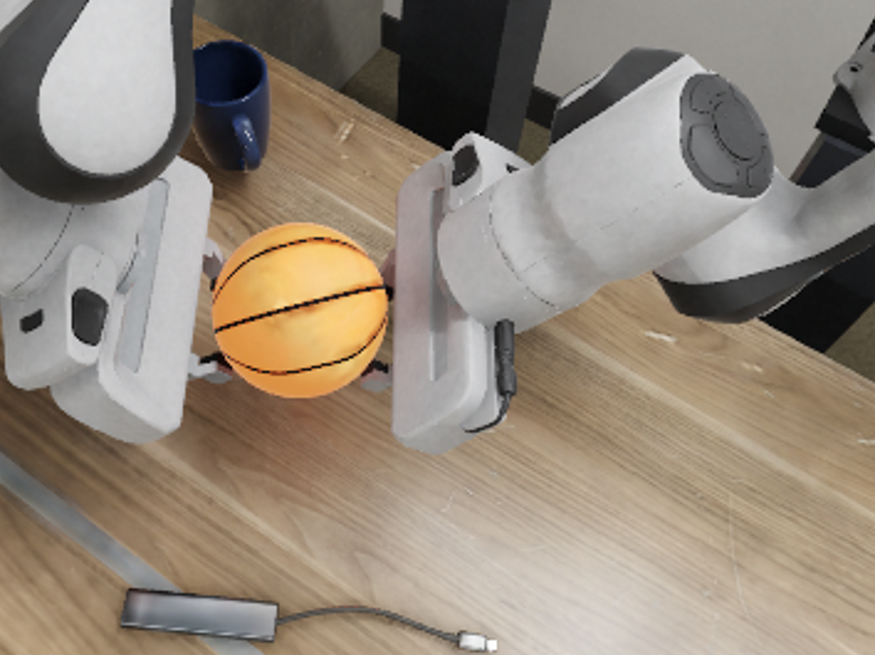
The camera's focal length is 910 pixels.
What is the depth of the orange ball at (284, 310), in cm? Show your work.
Physical size ≈ 11.6 cm
Opposite edges: (212, 310), (388, 310)
Size in the image = 388 − 212 = 176 px
Distance = focal length × physical size / size in the image = 910 × 11.6 / 176 = 60.0 cm
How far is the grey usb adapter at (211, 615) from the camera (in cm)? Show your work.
Physical size ≈ 11.1 cm
Opposite edges: (124, 607), (276, 622)
Size in the image = √((276 − 124)² + (622 − 607)²) = 153 px
Distance = focal length × physical size / size in the image = 910 × 11.1 / 153 = 66.0 cm
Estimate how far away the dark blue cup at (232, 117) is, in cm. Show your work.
Physical size ≈ 12.2 cm
Opposite edges: (232, 39), (232, 170)
Size in the image = 170 − 39 = 131 px
Distance = focal length × physical size / size in the image = 910 × 12.2 / 131 = 84.7 cm
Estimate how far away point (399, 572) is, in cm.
68.0
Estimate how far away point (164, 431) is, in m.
0.551
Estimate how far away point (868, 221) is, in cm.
48.3
